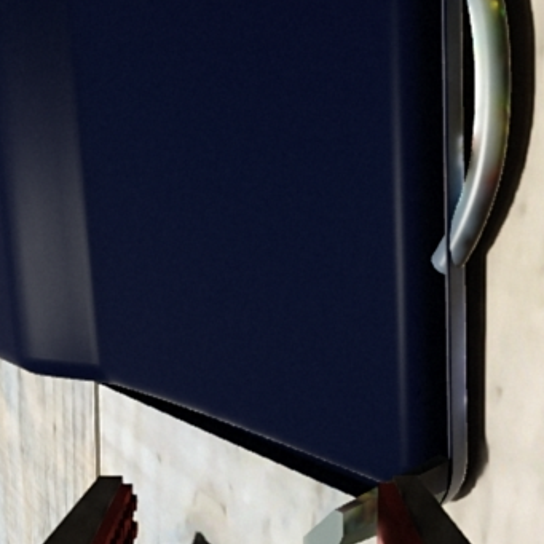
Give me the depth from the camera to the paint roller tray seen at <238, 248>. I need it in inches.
10.8 inches.

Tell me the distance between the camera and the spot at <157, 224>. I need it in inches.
12.0 inches.

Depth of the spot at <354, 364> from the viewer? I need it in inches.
9.6 inches.

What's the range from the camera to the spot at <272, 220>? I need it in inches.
10.3 inches.

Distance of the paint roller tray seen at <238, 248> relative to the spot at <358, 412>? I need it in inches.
2.7 inches.

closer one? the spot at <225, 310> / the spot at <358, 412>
The spot at <358, 412>.

